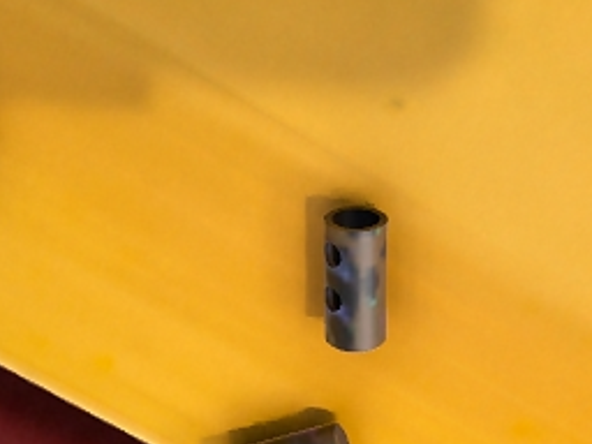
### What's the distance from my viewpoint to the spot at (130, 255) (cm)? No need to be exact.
From the lens, the spot at (130, 255) is about 20 cm away.

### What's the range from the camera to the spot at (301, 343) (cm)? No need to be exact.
The depth of the spot at (301, 343) is 21 cm.

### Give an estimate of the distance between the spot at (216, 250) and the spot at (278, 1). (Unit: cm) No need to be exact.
From the spot at (216, 250) to the spot at (278, 1) it is 4 cm.

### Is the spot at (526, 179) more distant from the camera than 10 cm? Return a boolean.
true

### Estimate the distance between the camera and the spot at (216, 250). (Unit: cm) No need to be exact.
The estimated depth of the spot at (216, 250) from the camera is 20 cm.

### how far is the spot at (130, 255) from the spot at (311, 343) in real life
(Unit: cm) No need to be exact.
As the crow flies, the spot at (311, 343) to the spot at (130, 255) is 3 cm.

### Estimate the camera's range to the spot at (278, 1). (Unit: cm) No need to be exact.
The distance between the lens and the spot at (278, 1) is 19 cm.

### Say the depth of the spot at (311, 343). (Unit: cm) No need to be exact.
Relative to the camera, the spot at (311, 343) sits at a depth of 21 cm.

